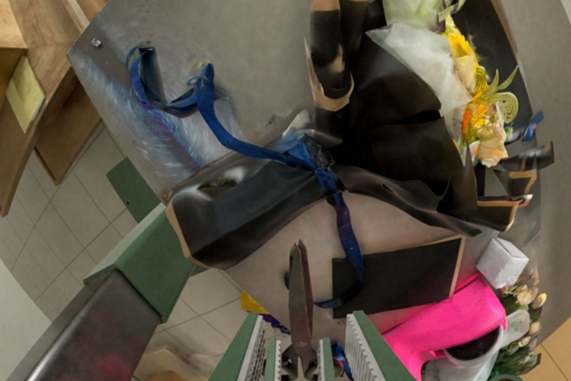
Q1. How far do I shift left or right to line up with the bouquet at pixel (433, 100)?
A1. Right by 8.2 centimeters.

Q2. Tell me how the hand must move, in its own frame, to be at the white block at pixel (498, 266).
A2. Right by 26.9 centimeters, then down by 4.3 centimeters, then forward by 18.0 centimeters.

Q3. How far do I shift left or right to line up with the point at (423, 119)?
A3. Right by 9.1 centimeters.

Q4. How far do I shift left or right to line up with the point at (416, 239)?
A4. Right by 14.5 centimeters.

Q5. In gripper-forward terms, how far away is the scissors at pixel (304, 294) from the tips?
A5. Approx. 1.1 centimeters.

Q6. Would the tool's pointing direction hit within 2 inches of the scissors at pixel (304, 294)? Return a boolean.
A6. True

